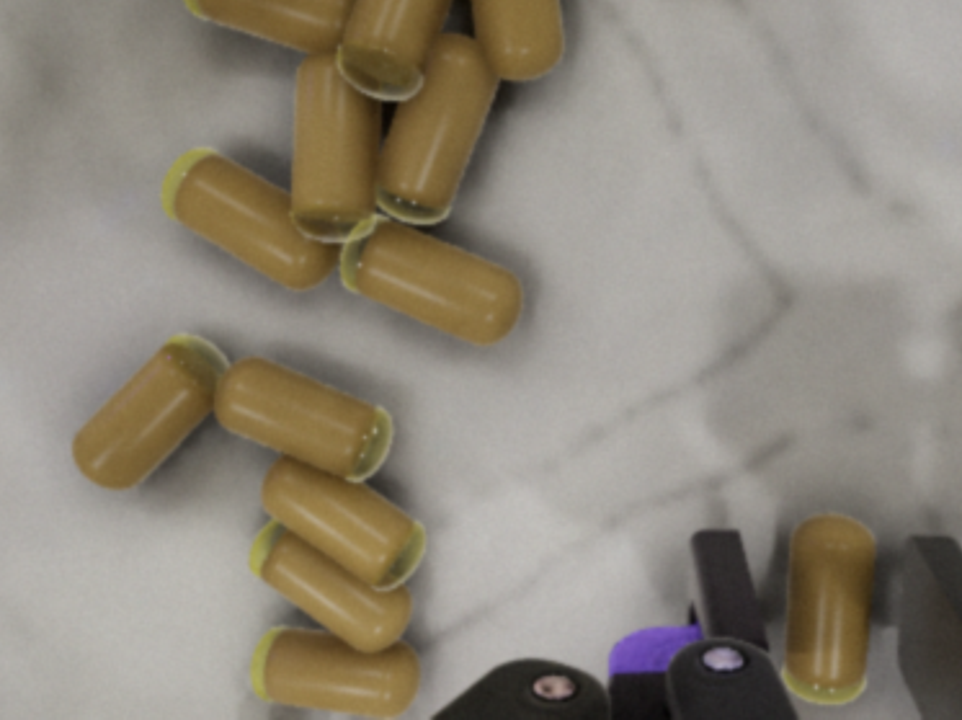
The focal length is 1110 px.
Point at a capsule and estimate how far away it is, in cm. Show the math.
Position in the image: (318, 421)
Opposite edges: (219, 382), (386, 452)
Size in pixels = √((386 − 219)² + (452 − 382)²) = 181 px
Real size ≈ 2.7 cm
Depth = focal length × real size / size in pixels = 1110 × 2.7 / 181 = 16.6 cm
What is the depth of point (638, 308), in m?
0.164
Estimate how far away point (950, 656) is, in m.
0.139
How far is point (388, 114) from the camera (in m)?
0.166
